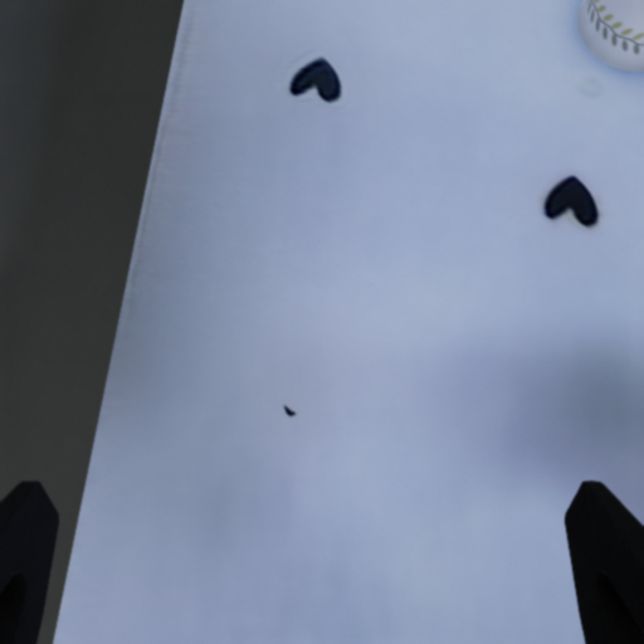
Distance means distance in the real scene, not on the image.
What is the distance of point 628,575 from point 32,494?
10.0cm

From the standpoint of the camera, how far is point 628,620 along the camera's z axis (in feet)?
0.341

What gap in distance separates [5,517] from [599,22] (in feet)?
1.226

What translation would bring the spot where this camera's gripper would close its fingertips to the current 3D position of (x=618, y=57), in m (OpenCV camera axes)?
(0.170, -0.183, 0.232)

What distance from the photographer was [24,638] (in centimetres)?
10.7

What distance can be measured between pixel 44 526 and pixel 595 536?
9.9cm

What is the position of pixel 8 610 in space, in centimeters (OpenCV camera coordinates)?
(-5.4, 4.9, 10.5)

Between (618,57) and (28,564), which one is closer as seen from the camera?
(28,564)

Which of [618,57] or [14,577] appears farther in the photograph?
[618,57]

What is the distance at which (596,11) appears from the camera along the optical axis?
1.116 feet

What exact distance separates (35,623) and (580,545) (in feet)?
0.328

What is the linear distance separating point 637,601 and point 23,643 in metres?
0.101

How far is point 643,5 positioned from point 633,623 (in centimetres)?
31.9

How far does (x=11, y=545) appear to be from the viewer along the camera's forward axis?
0.334 feet

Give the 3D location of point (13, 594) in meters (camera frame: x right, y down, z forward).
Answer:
(-0.053, 0.047, 0.106)

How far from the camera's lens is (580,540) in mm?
113

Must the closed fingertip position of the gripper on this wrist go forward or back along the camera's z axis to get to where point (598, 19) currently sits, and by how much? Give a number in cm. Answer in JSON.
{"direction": "forward", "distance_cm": 22.5}

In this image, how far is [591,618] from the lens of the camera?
0.108 meters

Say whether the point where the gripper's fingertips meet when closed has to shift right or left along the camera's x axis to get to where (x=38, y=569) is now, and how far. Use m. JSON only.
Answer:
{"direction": "left", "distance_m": 0.049}

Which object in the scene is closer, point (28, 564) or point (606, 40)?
point (28, 564)

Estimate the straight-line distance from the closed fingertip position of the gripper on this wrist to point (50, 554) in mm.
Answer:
51

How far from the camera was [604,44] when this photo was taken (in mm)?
347

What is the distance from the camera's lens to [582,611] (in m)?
0.112

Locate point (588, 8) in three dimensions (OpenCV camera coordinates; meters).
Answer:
(0.151, -0.178, 0.348)

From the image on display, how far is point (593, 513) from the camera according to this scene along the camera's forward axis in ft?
0.352
